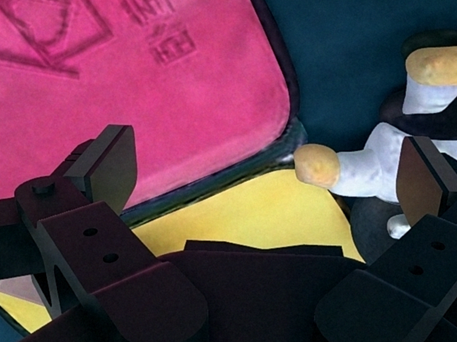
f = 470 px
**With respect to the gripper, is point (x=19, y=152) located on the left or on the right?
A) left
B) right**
A

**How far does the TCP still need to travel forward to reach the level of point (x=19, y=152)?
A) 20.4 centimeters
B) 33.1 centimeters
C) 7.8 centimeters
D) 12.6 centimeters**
D

